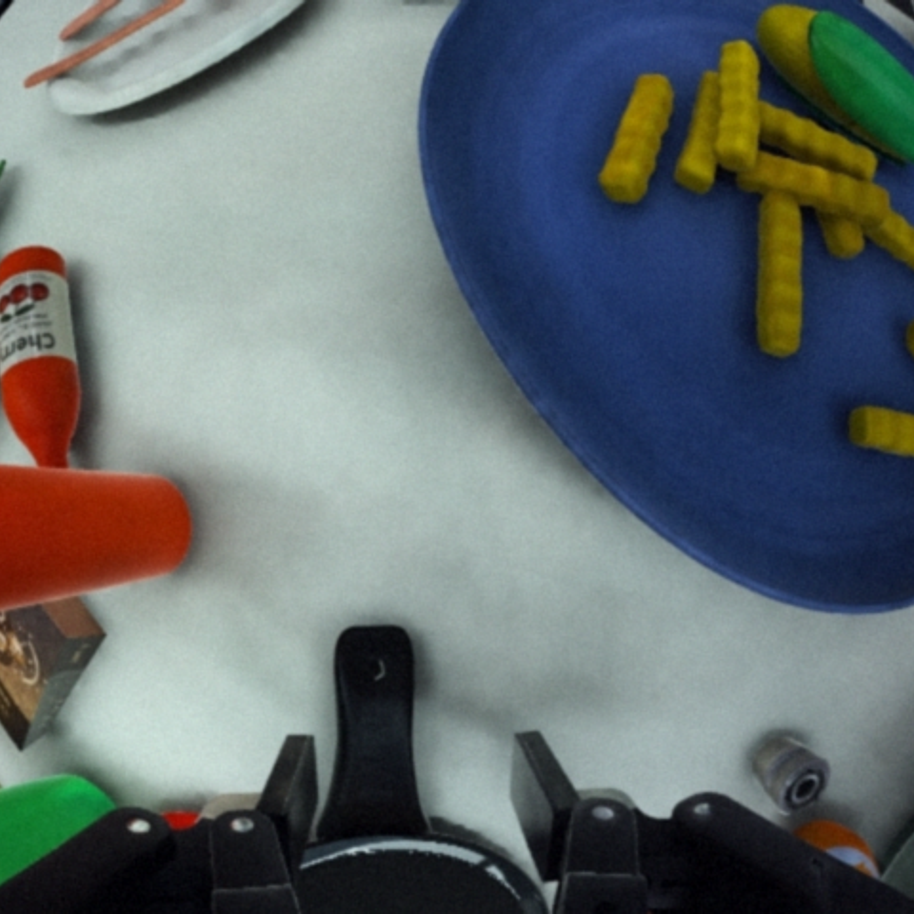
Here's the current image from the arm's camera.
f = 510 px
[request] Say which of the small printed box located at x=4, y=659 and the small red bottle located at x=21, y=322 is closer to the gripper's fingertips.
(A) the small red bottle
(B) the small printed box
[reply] B
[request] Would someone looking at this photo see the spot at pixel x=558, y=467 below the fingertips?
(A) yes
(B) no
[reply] B
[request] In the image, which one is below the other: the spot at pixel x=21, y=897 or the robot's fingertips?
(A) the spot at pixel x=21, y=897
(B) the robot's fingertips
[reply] A
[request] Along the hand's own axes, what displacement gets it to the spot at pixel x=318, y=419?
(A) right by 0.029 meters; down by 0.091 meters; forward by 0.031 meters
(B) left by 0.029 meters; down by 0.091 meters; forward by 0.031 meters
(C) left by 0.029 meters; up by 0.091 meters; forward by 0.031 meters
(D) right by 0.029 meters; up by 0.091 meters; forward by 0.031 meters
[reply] C
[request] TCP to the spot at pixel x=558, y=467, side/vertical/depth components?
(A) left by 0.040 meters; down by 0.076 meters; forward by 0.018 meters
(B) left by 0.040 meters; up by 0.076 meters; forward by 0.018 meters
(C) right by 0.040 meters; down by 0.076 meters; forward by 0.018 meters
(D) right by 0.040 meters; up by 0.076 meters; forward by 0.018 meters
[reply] D
